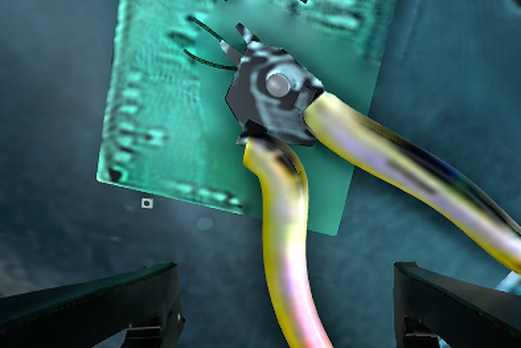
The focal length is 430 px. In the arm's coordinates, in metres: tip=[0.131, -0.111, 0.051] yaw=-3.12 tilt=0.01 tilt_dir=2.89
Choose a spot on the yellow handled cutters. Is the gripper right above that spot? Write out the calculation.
Yellow handled cutters: at (271, 101)
Going straight down, the gripper lands at: (291, 239)
Error right in the image ≈ -0.005 m
Error up in the image ≈ 0.041 m
Image right, in the arm's axes = (cos(yaw), sin(yaw)) = (cos(-3.12), sin(-3.12)) = (-1.000, -0.022)
Image up, in the arm's axes = (-sin(yaw), cos(yaw)) = (0.022, -1.000)
Move = error right * image right + error up * image up = -0.005 * (-1.000, -0.022) + 0.041 * (0.022, -1.000) = (0.006, -0.041) m
Goal = tip + move = (0.131, -0.111) + (0.006, -0.041) = (0.137, -0.152) m
Length of the move = sqrt(0.006^2 + (-0.041)^2) = 0.041 m
Lined up (within 0.02 m)? 0.041 >= 0.02, so no
